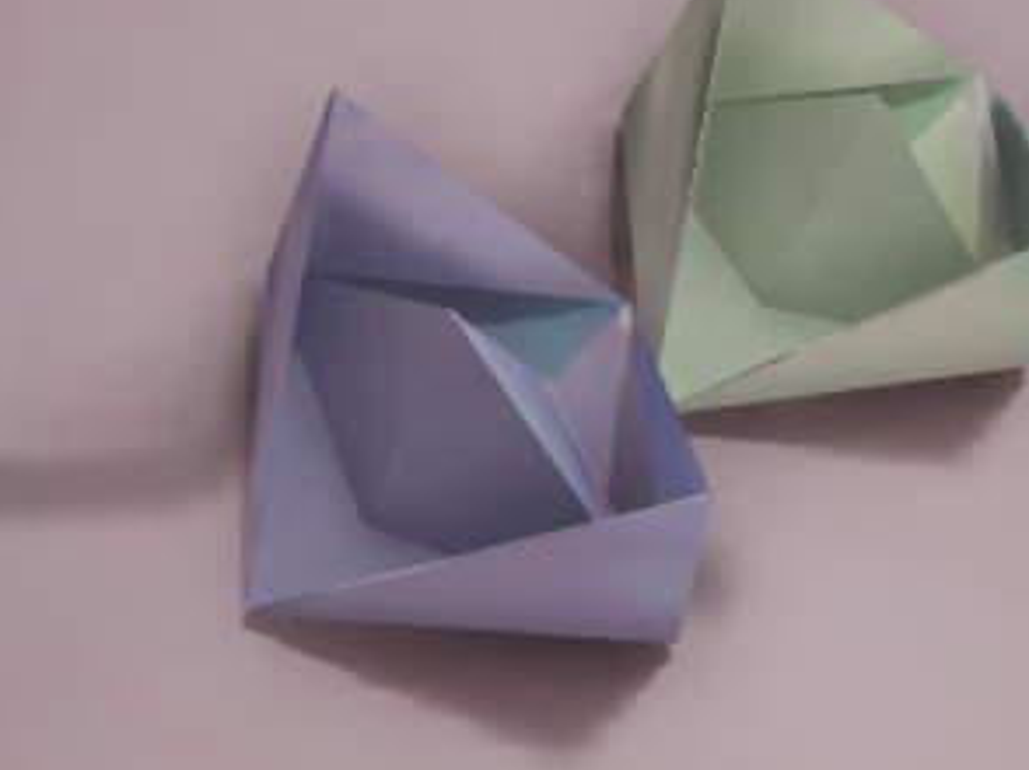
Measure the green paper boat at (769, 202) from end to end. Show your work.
True size ≈ 4.9 cm
Endpoints: (623, 105), (1016, 367)
Size in the image = √((1016 − 623)² + (367 − 105)²) = 472 px
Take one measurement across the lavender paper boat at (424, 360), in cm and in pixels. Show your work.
True size ≈ 3.6 cm
Endpoints: (262, 349), (661, 377)
Size in the image = √((661 − 262)² + (377 − 349)²) = 400 px
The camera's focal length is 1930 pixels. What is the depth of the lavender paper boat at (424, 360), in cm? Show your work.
Distance from the camera = focal length × true size / size in the image = 1930 × 3.6 / 400 = 17.4 cm
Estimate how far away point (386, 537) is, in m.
0.175
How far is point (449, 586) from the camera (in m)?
0.164
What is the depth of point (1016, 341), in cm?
19.0
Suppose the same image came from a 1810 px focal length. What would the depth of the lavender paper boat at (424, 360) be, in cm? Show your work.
Distance from the camera = focal length × true size / size in the image = 1810 × 3.6 / 400 = 16.3 cm
